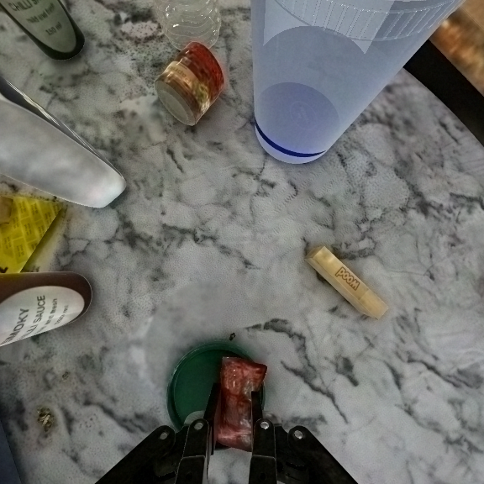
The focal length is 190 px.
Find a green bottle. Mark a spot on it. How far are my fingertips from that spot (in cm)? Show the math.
Where the fingertips would meet: at (236, 394), depth ≈ 15.2 cm
Green bottle: at (40, 26), depth ≈ 17.9 cm
Forward = object depth - fingertip depth = 17.9 - 15.2 = 2.7 cm
Right of the fingertips ≈ -18.9 cm
Down from the fingertips ≈ -33.1 cm
Distance = √(forward² + right² + down²) = √(2.7² + (-18.9)² + (-33.1)²) = 38.2 cm
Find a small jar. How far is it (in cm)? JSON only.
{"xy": [176, 84], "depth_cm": 15.9}
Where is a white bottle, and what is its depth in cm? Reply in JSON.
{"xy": [64, 159], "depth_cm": 11.9}
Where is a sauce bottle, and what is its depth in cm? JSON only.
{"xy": [21, 301], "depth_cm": 12.2}
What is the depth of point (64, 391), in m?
0.17
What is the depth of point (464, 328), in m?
0.18
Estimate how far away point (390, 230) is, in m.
0.19
